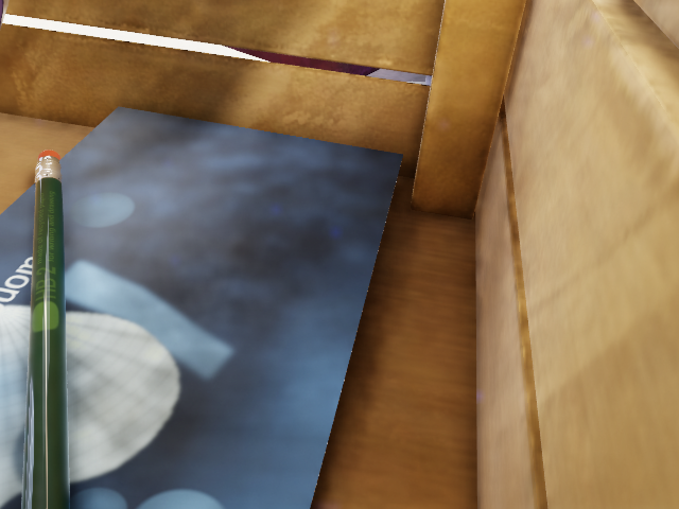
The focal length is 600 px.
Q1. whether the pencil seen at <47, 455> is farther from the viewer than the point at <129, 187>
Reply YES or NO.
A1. NO

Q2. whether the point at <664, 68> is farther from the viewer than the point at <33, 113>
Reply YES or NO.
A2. NO

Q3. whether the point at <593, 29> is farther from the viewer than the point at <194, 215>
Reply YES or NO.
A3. NO

